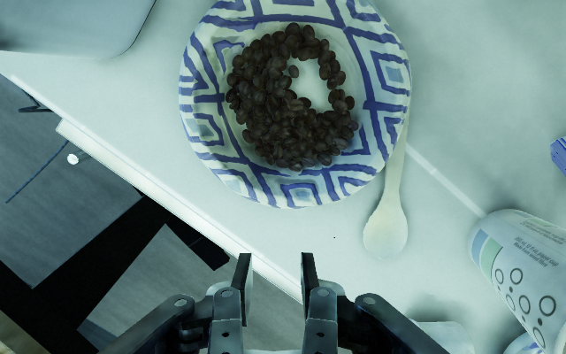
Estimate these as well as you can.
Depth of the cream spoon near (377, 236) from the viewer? 27.2 cm.
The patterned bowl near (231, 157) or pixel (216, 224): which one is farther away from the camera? Pixel (216, 224).
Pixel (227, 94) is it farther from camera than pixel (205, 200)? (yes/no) No.
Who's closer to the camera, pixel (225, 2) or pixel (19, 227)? Pixel (225, 2).
